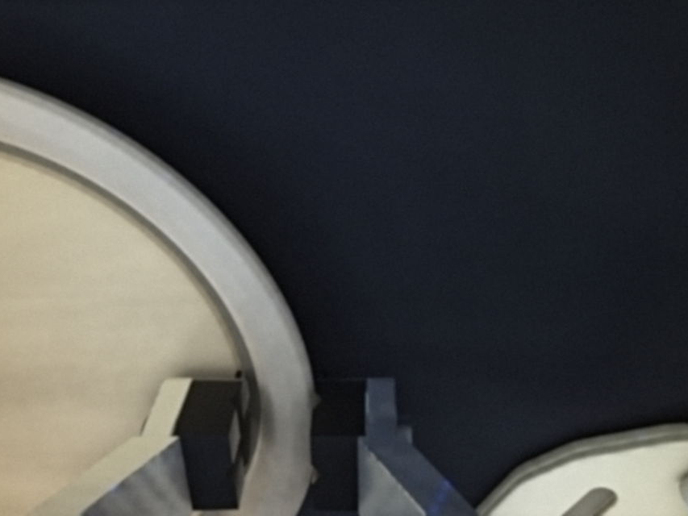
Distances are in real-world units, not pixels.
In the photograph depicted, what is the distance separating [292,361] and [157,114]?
0.051 meters

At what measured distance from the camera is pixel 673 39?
0.354 ft

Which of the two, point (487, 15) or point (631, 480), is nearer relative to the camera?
point (487, 15)

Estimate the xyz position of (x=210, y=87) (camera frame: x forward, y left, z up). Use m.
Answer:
(0.121, 0.024, 0.030)

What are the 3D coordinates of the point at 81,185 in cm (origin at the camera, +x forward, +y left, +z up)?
(11.5, 4.4, 1.2)

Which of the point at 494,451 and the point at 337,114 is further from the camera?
the point at 494,451

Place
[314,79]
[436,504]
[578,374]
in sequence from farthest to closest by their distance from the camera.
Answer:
1. [578,374]
2. [314,79]
3. [436,504]

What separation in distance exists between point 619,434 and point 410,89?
86mm

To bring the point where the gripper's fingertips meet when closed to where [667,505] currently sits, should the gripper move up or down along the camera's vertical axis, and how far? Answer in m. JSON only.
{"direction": "down", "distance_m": 0.025}

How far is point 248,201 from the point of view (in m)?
0.131

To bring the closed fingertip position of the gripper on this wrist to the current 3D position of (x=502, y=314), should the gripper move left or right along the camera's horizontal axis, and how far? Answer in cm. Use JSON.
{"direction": "right", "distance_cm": 4.3}

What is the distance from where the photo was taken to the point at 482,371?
0.143m

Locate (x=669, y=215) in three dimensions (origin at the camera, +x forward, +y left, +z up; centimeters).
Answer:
(12.2, -5.9, 0.8)

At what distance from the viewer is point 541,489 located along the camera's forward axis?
148 mm

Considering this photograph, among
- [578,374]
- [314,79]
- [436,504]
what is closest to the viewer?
[436,504]

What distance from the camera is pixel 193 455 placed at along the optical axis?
115 mm

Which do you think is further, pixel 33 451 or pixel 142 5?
pixel 33 451

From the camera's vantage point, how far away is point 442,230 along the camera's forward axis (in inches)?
5.07

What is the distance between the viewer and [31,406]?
0.451ft

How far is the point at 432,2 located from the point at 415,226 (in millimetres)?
40

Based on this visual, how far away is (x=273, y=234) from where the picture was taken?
13.4 centimetres

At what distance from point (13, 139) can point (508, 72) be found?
7.9 centimetres

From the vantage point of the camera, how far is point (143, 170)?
10.4cm

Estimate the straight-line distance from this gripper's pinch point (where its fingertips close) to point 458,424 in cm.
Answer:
4.2

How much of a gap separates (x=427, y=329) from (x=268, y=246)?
36mm

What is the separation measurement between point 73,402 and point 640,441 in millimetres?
116

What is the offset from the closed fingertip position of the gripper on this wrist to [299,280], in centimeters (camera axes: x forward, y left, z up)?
(0.6, -0.3, 2.4)
